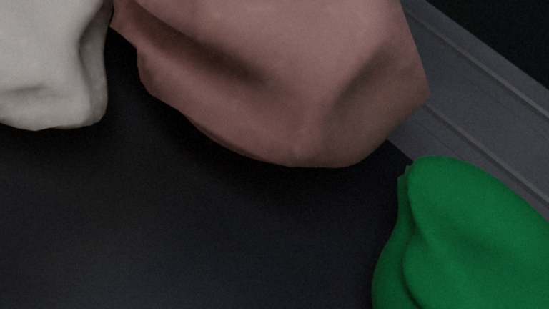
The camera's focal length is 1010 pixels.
Operator: For this image, determine the depth of pixel <299, 13>.
[a] 12.8 cm
[b] 26.6 cm
Robot: [b] 26.6 cm
Operator: Length of the straight line joining pixel <307, 11> and pixel <329, 26>, in centimeters?
Robot: 0.7 cm
Operator: What is the depth value of pixel <267, 199>?
[a] 35.4 cm
[b] 16.8 cm
Robot: [a] 35.4 cm
Operator: From where this photo was taken, how far away is pixel <329, 26>?
[a] 26.5 cm
[b] 79.9 cm
[c] 46.0 cm
[d] 15.3 cm
Robot: [a] 26.5 cm
Operator: Let me know the depth of pixel <307, 11>.
[a] 15.8 cm
[b] 26.5 cm
Robot: [b] 26.5 cm
Operator: Give me the direct distance from pixel <439, 167> to pixel <267, 199>.
[a] 2.1 cm
[b] 7.6 cm
[c] 3.3 cm
[d] 5.0 cm
Robot: [b] 7.6 cm
Operator: Depth of pixel <372, 46> from the viewer?
[a] 26.7 cm
[b] 48.6 cm
[c] 88.5 cm
[d] 161.1 cm
Robot: [a] 26.7 cm
Operator: please estimate depth for pixel <246, 43>
[a] 55.4 cm
[b] 27.0 cm
Robot: [b] 27.0 cm
